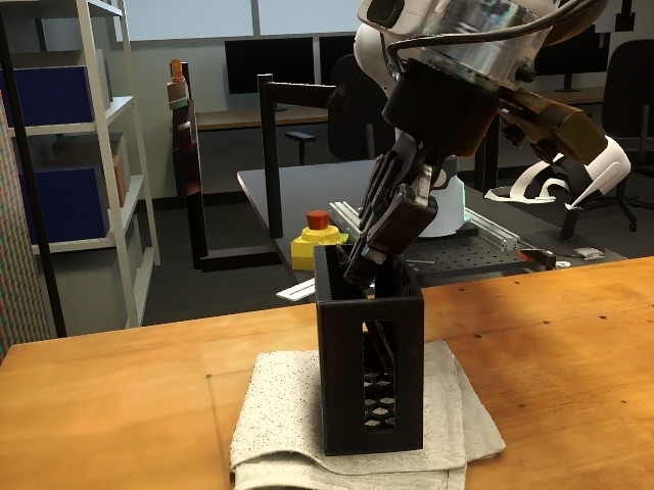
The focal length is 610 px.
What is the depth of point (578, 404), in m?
0.548
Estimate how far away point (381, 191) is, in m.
0.447
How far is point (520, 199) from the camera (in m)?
1.104
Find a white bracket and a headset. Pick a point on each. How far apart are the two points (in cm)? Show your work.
White bracket: at (302, 287), depth ≈ 100.2 cm
Headset: at (581, 176), depth ≈ 106.8 cm
Gap in the image plane ≈ 52.6 cm
Depth gap = 106.8 − 100.2 = 6.6 cm
Total distance = √(gap in the image plane² + depth gap²) = √(52.6² + 6.6²) = 53.0 cm
